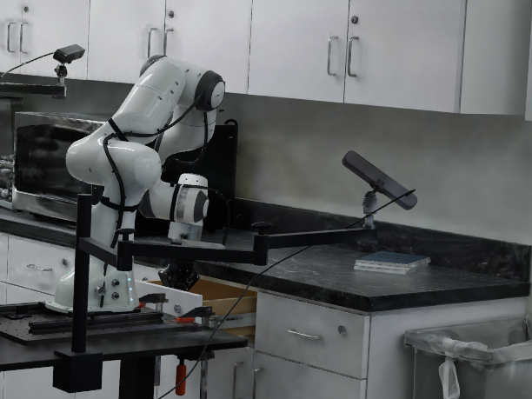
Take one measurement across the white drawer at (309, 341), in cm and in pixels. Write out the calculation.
Actual size ≈ 16.3 cm
Opposite edges: (305, 363), (318, 304)
Apparent size = √((318 - 305)² + (363 - 304)²) = 60 px
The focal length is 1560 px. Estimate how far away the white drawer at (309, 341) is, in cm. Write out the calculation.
Depth = focal length × actual size / apparent size = 1560 × 16.3 / 60 = 423.8 cm
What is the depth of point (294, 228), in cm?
491.0
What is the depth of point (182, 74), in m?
3.75
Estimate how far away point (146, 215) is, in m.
4.09
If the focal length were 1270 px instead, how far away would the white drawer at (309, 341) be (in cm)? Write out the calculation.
Depth = focal length × actual size / apparent size = 1270 × 16.3 / 60 = 345.0 cm
